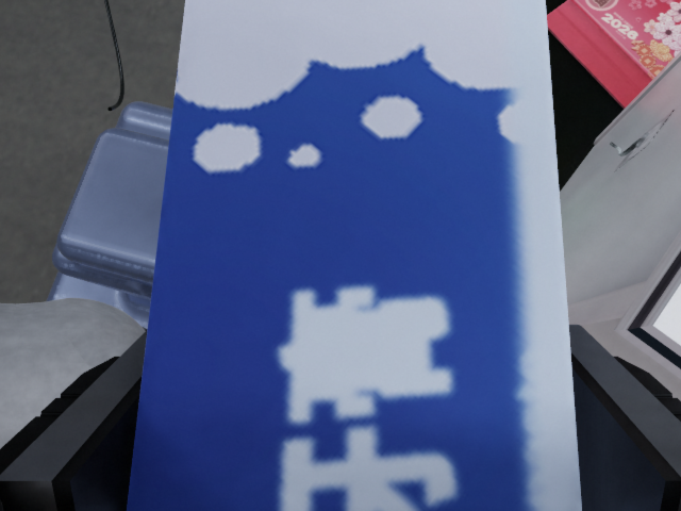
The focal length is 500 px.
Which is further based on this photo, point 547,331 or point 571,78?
point 571,78

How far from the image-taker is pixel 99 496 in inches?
1.95

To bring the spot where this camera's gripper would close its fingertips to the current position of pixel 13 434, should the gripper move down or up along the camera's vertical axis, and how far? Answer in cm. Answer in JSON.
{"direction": "down", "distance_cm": 8.0}

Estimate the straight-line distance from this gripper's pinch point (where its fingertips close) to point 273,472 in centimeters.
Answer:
2.7

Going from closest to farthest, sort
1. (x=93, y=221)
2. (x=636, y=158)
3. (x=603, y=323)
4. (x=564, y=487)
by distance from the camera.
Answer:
(x=564, y=487), (x=603, y=323), (x=636, y=158), (x=93, y=221)

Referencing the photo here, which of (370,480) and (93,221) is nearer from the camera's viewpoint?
(370,480)

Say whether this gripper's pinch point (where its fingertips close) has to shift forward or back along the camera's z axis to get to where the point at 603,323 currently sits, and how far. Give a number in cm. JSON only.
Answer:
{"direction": "forward", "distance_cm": 9.0}

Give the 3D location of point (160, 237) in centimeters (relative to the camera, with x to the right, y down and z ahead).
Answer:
(-2.2, -0.2, 6.1)

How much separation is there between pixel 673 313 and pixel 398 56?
0.361 feet

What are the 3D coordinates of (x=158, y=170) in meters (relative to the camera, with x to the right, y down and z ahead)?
(-0.259, -0.120, 0.729)

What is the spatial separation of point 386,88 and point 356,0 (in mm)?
14

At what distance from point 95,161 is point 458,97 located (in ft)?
2.546

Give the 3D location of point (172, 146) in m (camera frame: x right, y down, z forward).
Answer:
(-0.021, -0.014, 0.064)

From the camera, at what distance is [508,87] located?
0.064 meters

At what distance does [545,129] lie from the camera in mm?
63

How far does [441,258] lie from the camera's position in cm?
5.9

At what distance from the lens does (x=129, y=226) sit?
2.340 feet

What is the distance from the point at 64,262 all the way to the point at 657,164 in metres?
0.794

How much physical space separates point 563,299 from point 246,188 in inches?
1.57

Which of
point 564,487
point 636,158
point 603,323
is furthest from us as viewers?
point 636,158

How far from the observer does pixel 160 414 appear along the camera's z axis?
56mm

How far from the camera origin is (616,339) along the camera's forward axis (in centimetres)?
17.2

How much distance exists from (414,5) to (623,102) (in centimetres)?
80.7

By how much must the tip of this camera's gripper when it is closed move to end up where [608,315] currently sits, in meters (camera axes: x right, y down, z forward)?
(0.087, -0.001, 0.089)

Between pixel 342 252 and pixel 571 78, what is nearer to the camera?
pixel 342 252

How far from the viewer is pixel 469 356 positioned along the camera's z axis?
5.6 centimetres

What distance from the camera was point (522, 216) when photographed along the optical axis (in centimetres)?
6.0
